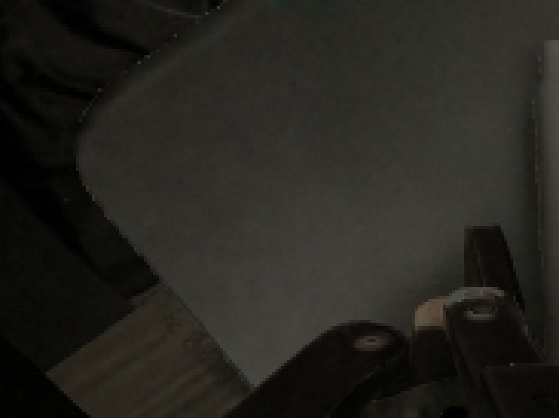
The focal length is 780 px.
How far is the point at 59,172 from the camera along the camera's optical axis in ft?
3.67

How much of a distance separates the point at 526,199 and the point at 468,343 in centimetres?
8.6

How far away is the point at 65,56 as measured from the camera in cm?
117.2

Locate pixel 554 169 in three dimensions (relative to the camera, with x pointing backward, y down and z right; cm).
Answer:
(-17.5, -0.9, 6.4)

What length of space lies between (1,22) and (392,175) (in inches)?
43.74

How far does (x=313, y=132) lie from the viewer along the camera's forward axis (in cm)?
19.1

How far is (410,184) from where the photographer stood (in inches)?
7.34

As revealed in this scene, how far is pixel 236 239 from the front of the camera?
18.6 cm

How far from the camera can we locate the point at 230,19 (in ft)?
0.65

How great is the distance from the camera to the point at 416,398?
115 mm

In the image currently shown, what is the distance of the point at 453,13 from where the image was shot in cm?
19.7

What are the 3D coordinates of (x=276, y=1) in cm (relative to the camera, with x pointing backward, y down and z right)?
(-19.9, -5.2, 0.0)

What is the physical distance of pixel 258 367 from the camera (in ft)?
0.59

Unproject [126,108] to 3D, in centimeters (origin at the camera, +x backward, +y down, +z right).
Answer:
(-19.5, -2.4, -3.5)

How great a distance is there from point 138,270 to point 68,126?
0.753 feet
